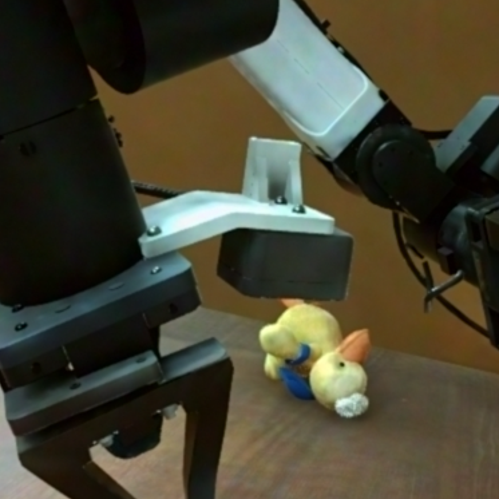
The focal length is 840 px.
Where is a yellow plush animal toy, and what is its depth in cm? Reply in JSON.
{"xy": [335, 371], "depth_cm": 70.9}
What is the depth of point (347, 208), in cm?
88.5
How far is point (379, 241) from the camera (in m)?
0.895
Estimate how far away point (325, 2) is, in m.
0.799
